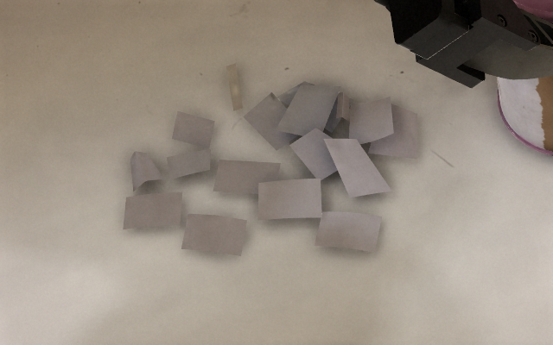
How far are pixel <372, 13> and the paper scrap at <270, 110> from each other? Reply in plain English.
The paper scrap at <270, 110> lies at a distance from pixel <372, 13> of about 77 millimetres.
Judging from the image, how far is pixel <273, 310> from pixel <194, 59>? Reply in plain English.
The actual distance between pixel <273, 310> and pixel <194, 59> is close to 157 millimetres.
depth from camera for the paper scrap at <270, 110>
Reply in plain English.
The camera sees the paper scrap at <270, 110> at a depth of 782 millimetres.
How far away from the viewer does pixel <296, 186> sit? Reply in plain English.
Measured from the camera, pixel <296, 186> is 751 millimetres away.
Based on this photo, what's the distance between pixel <149, 249> and pixel <36, 285>? Reply in plain English.
In the real scene, pixel <149, 249> and pixel <36, 285> are separated by 57 millimetres, point to point.
Along the viewing direction, how far away is pixel <273, 310>? Reply in plain English.
The z-distance from the camera to pixel <273, 310> is 724 millimetres.
I'm wondering how far pixel <296, 186> is from pixel <79, 228>. Reply in plain English.
In the real scene, pixel <79, 228> and pixel <296, 186> are separated by 111 millimetres, point to point.
